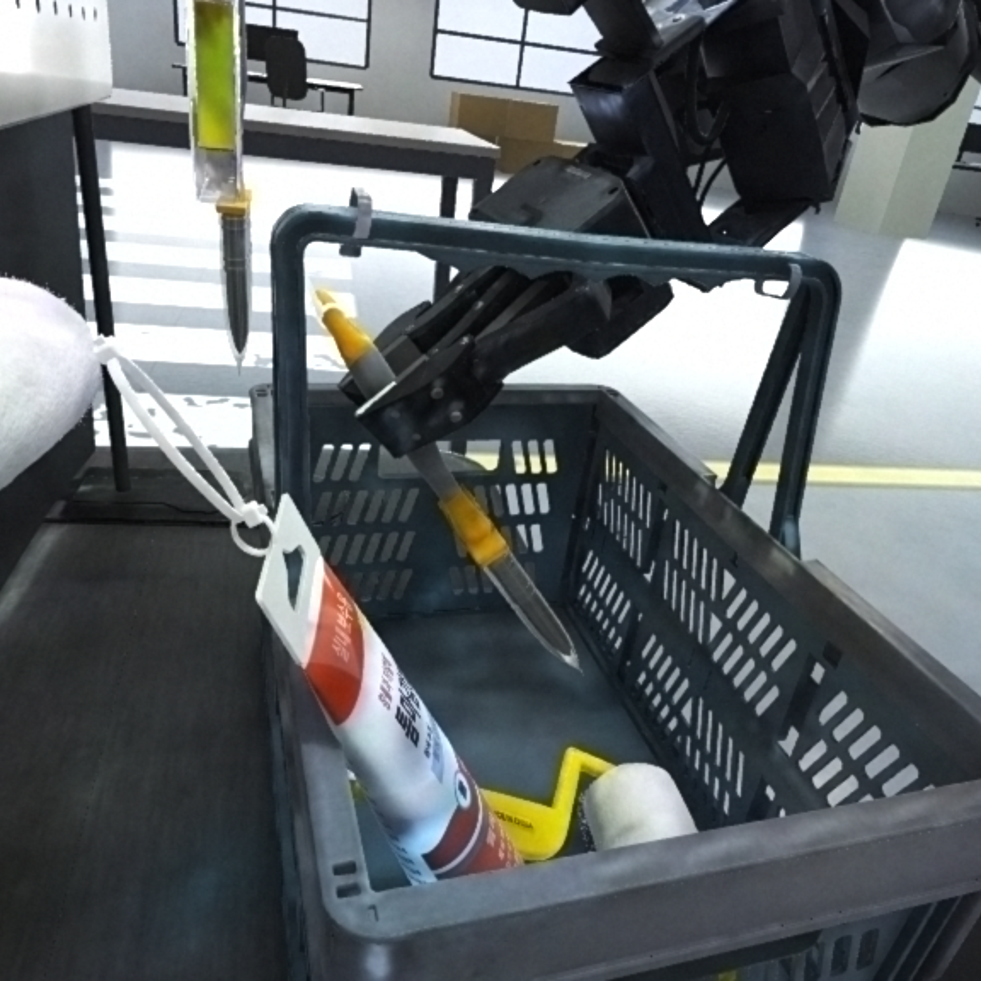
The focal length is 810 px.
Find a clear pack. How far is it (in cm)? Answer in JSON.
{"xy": [212, 86], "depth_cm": 27.0}
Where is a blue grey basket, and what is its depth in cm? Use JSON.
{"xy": [348, 912], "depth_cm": 16.0}
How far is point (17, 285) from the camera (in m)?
0.183
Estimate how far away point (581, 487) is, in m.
0.481
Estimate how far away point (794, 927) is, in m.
0.200
